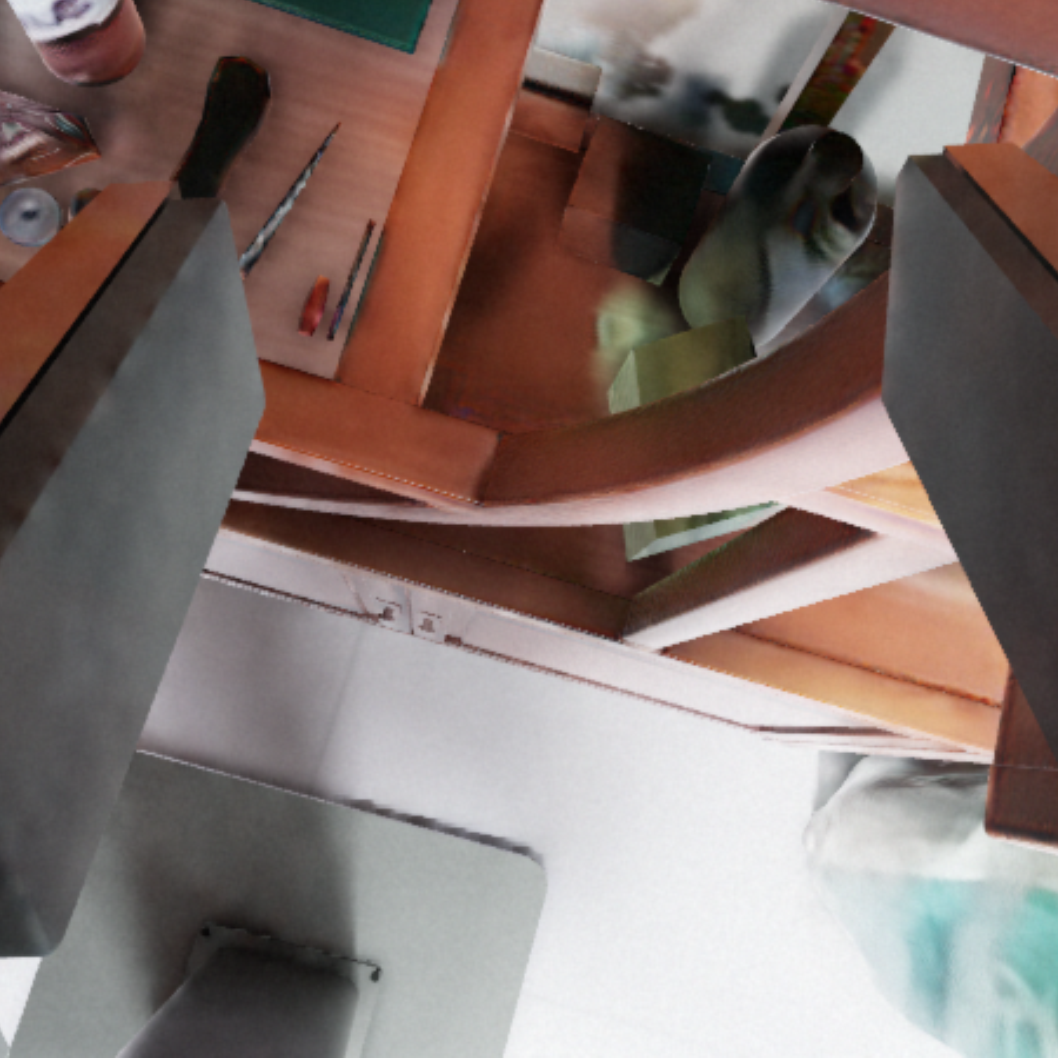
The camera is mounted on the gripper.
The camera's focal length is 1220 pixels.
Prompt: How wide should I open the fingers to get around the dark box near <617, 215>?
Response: 3.0 in

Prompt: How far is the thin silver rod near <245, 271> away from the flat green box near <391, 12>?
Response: 4.8 in

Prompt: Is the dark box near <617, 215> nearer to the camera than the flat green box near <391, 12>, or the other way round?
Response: the flat green box

